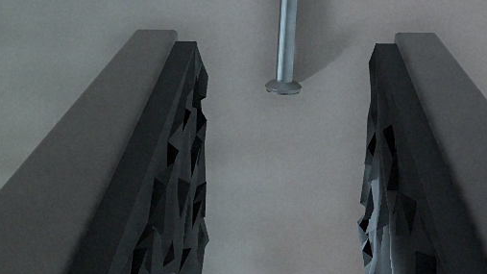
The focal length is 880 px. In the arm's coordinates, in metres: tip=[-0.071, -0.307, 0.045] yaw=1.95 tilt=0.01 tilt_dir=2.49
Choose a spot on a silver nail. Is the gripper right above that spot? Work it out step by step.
Silver nail: pixel (285, 7)
Where the gripper would land: (285, 81)
Error right in the picture ≈ -0.001 m
Error up in the picture ≈ 0.009 m
Picture right, in the arm's axes = (cos(yaw), sin(yaw)) = (cos(1.95), sin(1.95)) = (-0.370, 0.929)
Picture up, in the arm's axes = (-sin(yaw), cos(yaw)) = (-0.929, -0.370)
Move = error right × picture right + error up × picture up = -0.001 × (-0.370, 0.929) + 0.009 × (-0.929, -0.370) = (-0.008, -0.004) m
Goal = tip + move = (-0.071, -0.307) + (-0.008, -0.004) = (-0.079, -0.311) m
Length of the move = √((-0.008)² + (-0.004)²) = 0.009 m
Lined up (within 0.02 m)? 0.009 < 0.02, so yes
